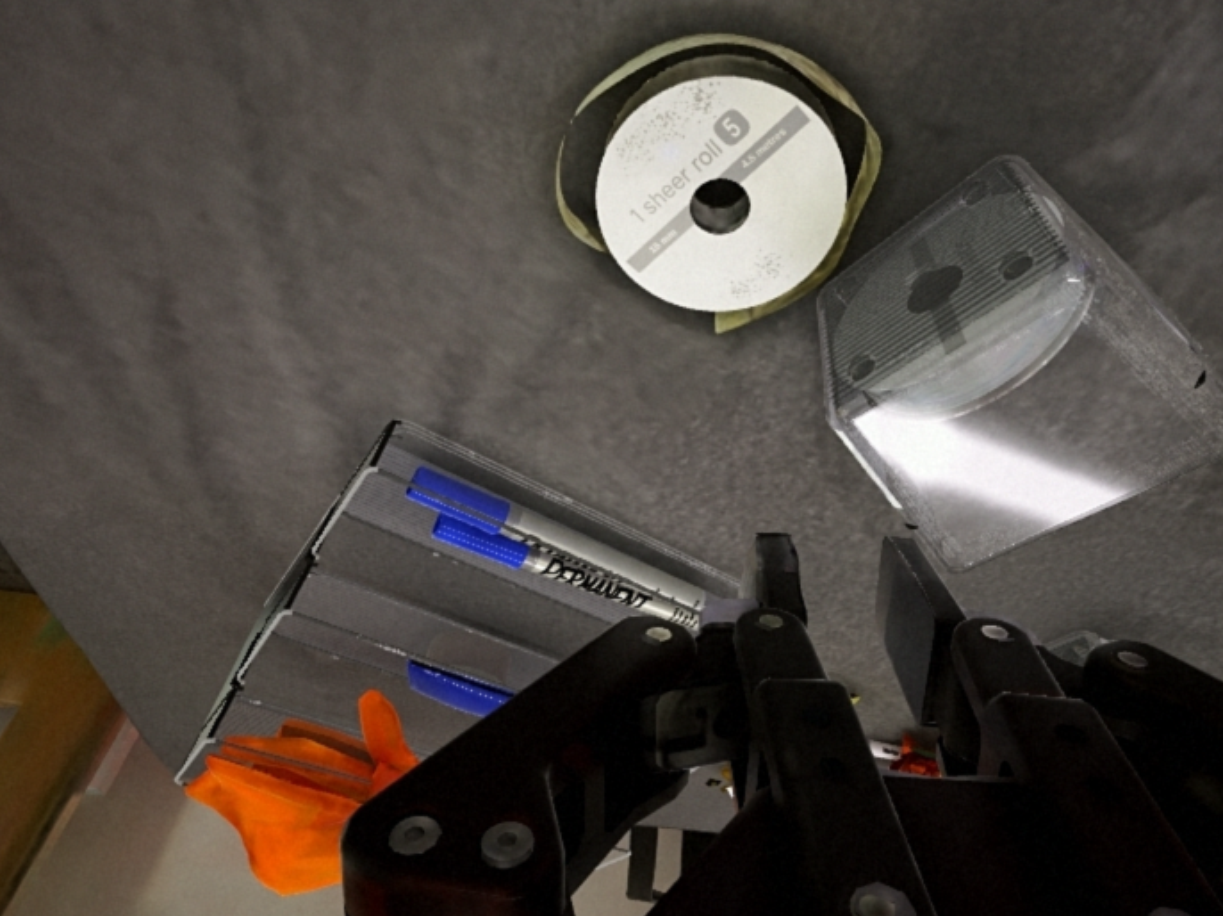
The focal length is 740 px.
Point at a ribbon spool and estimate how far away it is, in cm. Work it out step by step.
Position in the image: (681, 114)
Edge pixels: (645, 290), (789, 48)
Apparent size = √((789 − 645)² + (290 − 48)²) = 282 px
Actual size ≈ 8.9 cm
Depth = focal length × actual size / apparent size = 740 × 8.9 / 282 = 23.4 cm
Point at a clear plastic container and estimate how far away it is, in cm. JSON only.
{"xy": [1059, 353], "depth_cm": 19.8}
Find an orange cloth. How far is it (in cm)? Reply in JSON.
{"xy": [291, 820], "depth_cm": 37.0}
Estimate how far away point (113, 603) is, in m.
0.464
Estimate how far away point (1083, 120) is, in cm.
24.0
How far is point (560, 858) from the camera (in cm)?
7.6
